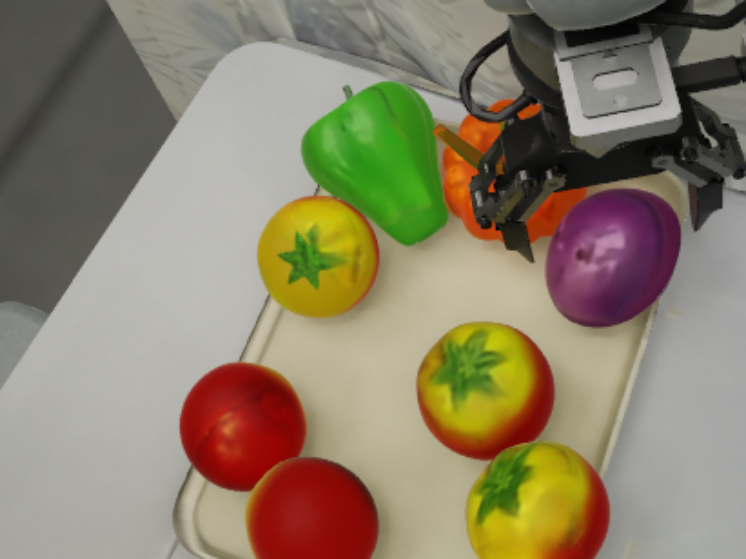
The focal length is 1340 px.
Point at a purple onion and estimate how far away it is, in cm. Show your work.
Position in the image: (607, 278)
Edge pixels: (612, 189), (612, 326)
Span in pixels = 326 − 189 = 137 px
Physical span ≈ 7.7 cm
Depth = focal length × physical span ÷ span in pixels = 1340 × 7.7 ÷ 137 = 75.3 cm
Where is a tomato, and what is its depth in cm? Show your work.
Position in the image: (298, 265)
Edge pixels: (255, 256), (378, 256)
Span in pixels = 378 − 255 = 123 px
Physical span ≈ 7.2 cm
Depth = focal length × physical span ÷ span in pixels = 1340 × 7.2 ÷ 123 = 78.4 cm
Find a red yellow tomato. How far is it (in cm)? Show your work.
Position in the image: (325, 530)
Edge pixels: (245, 524), (378, 524)
Span in pixels = 378 − 245 = 133 px
Physical span ≈ 7.0 cm
Depth = focal length × physical span ÷ span in pixels = 1340 × 7.0 ÷ 133 = 70.5 cm
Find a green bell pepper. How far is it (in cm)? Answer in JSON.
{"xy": [371, 127], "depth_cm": 78.4}
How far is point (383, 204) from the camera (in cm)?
79.6
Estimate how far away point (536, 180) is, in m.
0.648
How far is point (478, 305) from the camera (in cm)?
79.0
